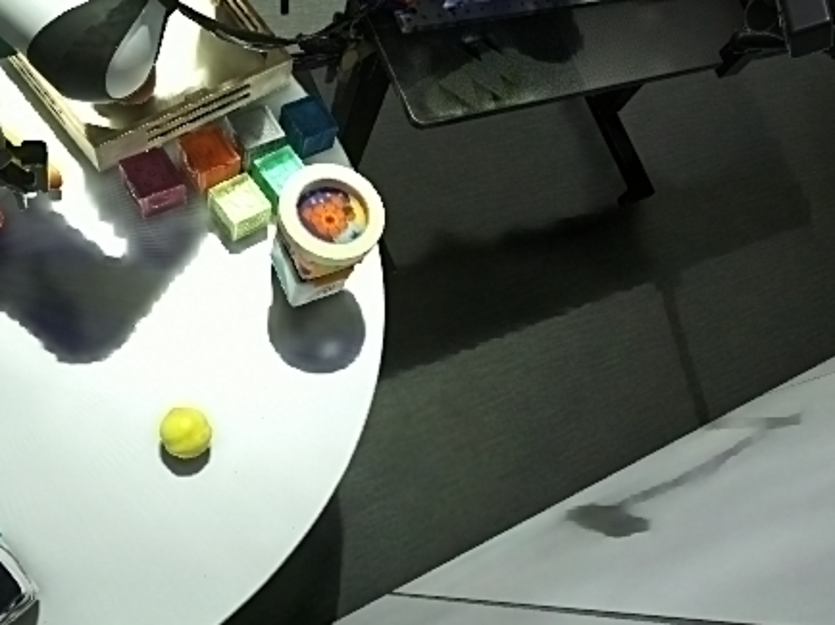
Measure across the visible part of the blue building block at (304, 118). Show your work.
Real size ≈ 7.0 cm
Edges: (297, 100), (319, 151)
Size in pixels = √((319 − 297)² + (151 − 100)²) = 56 px
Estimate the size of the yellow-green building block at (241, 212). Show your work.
Real size ≈ 6.8 cm
Edges: (226, 181), (251, 232)
Size in pixels = √((251 − 226)² + (232 − 181)²) = 57 px
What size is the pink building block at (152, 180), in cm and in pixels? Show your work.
Real size ≈ 7.3 cm
Edges: (142, 151), (164, 211)
Size in pixels = √((164 − 142)² + (211 − 151)²) = 64 px
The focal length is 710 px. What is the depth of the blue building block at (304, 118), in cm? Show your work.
Distance = focal length × real size ÷ size in pixels = 710 × 7.0 ÷ 56 = 88.8 cm
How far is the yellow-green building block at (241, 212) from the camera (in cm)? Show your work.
Distance = focal length × real size ÷ size in pixels = 710 × 6.8 ÷ 57 = 84.7 cm
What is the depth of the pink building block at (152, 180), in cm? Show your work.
Distance = focal length × real size ÷ size in pixels = 710 × 7.3 ÷ 64 = 81.0 cm
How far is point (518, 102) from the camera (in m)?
1.093
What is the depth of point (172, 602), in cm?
77.2
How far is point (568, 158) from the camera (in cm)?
208.4
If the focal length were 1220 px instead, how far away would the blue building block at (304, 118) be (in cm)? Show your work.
Distance = focal length × real size ÷ size in pixels = 1220 × 7.0 ÷ 56 = 152.5 cm
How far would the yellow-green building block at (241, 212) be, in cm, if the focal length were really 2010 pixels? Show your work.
Distance = focal length × real size ÷ size in pixels = 2010 × 6.8 ÷ 57 = 239.8 cm
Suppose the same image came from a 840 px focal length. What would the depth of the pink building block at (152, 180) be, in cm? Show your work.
Distance = focal length × real size ÷ size in pixels = 840 × 7.3 ÷ 64 = 95.8 cm
